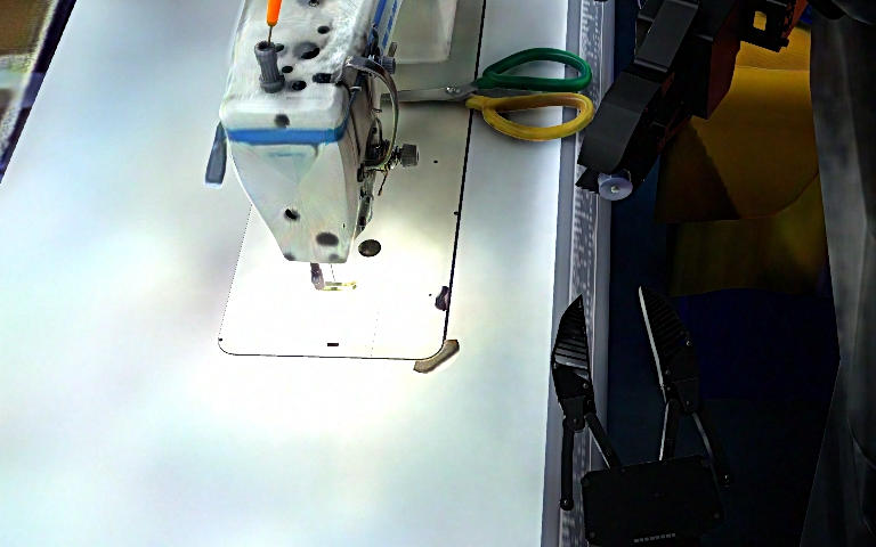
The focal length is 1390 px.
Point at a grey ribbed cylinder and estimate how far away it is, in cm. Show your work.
Position in the image: (262, 55)
Endpoints: (262, 41), (275, 93)
Apparent size = sqrt((275 - 262)^2 + (93 - 41)^2) = 54 px
Actual size ≈ 3.7 cm
Depth = focal length * actual size / apparent size = 1390 * 3.7 / 54 = 95.2 cm
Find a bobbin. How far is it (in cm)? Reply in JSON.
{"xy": [609, 190], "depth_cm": 85.4}
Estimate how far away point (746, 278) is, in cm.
171.1
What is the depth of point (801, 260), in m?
1.665
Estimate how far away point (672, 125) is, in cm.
93.2
